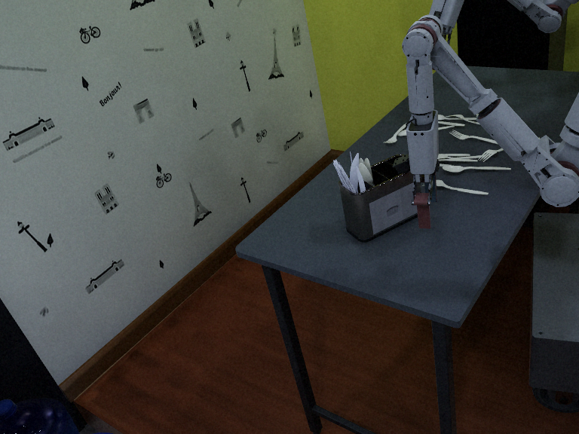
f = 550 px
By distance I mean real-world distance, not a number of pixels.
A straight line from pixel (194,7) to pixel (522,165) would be 4.6 ft long.
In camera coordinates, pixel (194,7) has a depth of 7.1 ft.
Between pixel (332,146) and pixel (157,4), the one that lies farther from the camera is pixel (332,146).
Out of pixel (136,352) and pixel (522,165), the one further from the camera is pixel (136,352).
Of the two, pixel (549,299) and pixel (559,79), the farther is pixel (559,79).
